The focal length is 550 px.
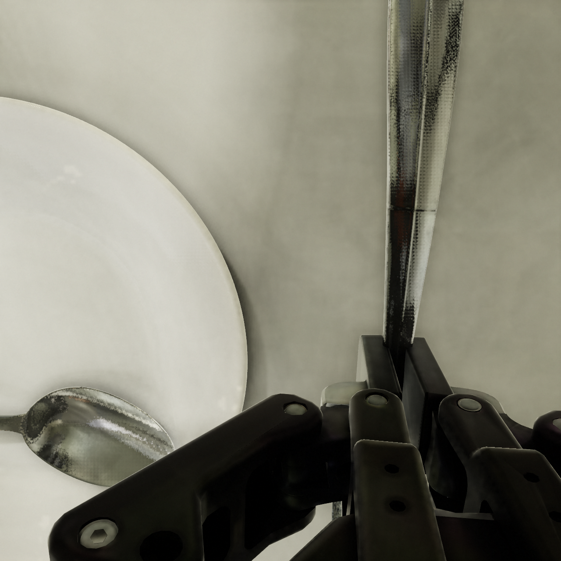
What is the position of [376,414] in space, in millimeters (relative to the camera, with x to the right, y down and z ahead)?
(20, 28, 115)

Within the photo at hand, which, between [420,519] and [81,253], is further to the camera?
[81,253]

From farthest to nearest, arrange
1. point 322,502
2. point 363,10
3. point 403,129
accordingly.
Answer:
point 363,10 → point 403,129 → point 322,502

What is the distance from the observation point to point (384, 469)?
3.60 inches

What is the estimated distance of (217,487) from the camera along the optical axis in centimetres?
9.6

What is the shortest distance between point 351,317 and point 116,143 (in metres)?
0.101

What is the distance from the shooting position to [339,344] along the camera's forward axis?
0.204 m

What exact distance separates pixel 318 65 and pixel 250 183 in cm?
4.5

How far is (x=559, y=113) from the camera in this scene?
0.185m

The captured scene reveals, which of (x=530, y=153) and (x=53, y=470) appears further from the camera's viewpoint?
(x=53, y=470)

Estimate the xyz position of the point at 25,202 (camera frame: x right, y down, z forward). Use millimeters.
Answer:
(-87, -27, 187)

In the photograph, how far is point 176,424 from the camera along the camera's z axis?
0.200 m

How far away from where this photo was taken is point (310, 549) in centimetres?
8.3

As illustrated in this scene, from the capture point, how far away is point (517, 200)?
0.192m

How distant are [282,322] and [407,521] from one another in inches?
4.93

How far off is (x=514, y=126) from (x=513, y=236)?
0.038 meters

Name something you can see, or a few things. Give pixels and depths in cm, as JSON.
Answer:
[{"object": "silver spoon", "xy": [64, 419], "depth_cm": 20.6}]

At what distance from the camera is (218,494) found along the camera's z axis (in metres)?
0.097
